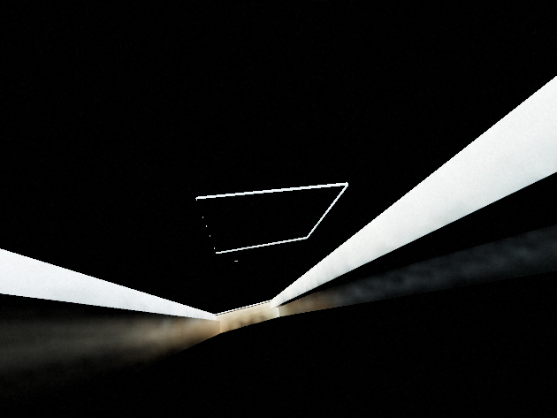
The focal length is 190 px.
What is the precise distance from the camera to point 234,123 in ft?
0.27

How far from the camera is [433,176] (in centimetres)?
17.4

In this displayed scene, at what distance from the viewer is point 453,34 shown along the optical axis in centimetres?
7.3

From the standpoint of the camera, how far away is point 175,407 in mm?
70

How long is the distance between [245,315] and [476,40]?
4.341ft

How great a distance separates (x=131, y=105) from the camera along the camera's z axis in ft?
0.22

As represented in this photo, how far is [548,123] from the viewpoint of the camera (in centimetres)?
10.9

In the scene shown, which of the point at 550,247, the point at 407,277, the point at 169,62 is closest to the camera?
the point at 169,62

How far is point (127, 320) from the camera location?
0.22 m

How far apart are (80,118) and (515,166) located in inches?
9.25

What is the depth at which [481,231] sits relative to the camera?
180 mm

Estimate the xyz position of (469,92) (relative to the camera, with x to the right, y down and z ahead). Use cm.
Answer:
(10.3, -6.3, 10.1)

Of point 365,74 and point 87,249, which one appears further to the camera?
point 87,249

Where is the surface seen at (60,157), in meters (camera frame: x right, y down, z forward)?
(-0.092, -0.022, 0.077)

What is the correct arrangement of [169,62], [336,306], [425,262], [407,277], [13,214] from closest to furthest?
[169,62]
[13,214]
[425,262]
[407,277]
[336,306]

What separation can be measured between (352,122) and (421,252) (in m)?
0.23

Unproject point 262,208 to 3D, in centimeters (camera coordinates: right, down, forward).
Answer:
(-1.4, -0.1, 15.3)

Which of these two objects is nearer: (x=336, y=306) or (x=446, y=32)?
(x=446, y=32)

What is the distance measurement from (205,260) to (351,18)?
0.24m

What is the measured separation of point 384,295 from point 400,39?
338 mm

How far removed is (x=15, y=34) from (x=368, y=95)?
0.12 metres

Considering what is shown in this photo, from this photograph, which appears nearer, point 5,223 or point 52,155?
point 52,155

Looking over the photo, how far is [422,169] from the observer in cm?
16.3
